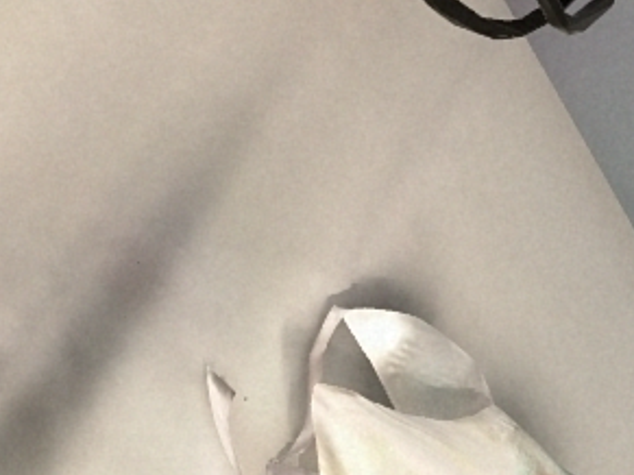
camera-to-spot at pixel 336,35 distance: 87.0 cm
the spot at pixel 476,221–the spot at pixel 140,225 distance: 33.4 cm
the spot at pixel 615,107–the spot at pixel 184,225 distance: 49.9 cm
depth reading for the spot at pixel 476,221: 95.8 cm
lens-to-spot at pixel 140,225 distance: 68.6 cm
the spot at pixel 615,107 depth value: 110.1 cm
